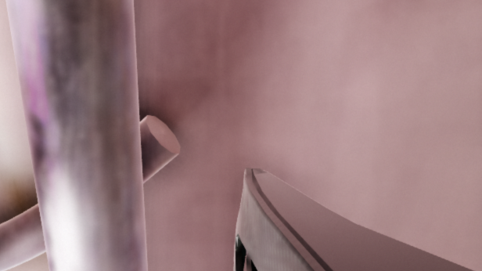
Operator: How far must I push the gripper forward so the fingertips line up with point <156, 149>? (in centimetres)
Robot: 1.3 cm
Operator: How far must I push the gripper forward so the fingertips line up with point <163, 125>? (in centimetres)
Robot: 2.1 cm
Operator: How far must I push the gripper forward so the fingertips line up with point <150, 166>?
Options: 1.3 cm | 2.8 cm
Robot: 1.3 cm
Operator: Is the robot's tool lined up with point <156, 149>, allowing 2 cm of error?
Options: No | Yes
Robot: Yes
